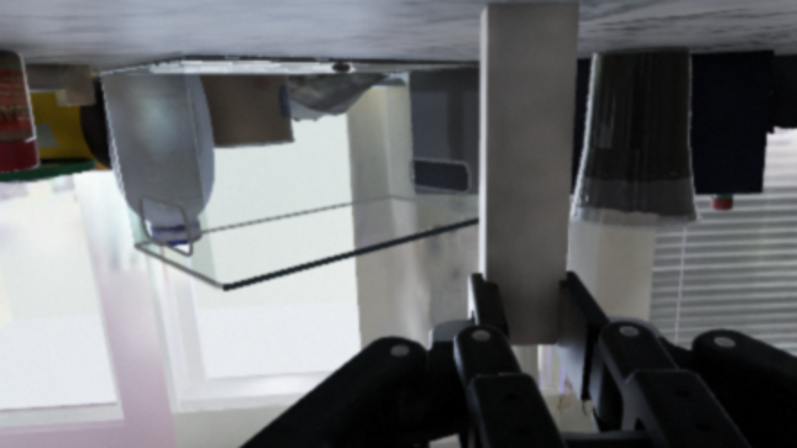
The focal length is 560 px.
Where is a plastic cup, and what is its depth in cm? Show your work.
Pixel: (619, 141)
Edges: (636, 48), (636, 230)
Size in the image = 230 - 48 = 182 px
Actual size ≈ 12.1 cm
Depth = focal length · actual size / size in the image = 560 · 12.1 / 182 = 37.2 cm
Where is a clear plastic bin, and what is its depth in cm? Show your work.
Pixel: (227, 156)
Edges: (289, 53), (289, 274)
Size in the image = 274 - 53 = 221 px
Actual size ≈ 12.7 cm
Depth = focal length · actual size / size in the image = 560 · 12.7 / 221 = 32.2 cm
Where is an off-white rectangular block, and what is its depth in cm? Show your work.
Pixel: (540, 177)
Edges: (526, 345), (530, 1)
Size in the image = √((530 - 526)² + (345 - 1)²) = 344 px
Actual size ≈ 9.4 cm
Depth = focal length · actual size / size in the image = 560 · 9.4 / 344 = 15.3 cm
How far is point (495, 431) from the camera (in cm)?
8.8
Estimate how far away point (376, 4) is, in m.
0.164
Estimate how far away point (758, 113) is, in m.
0.458
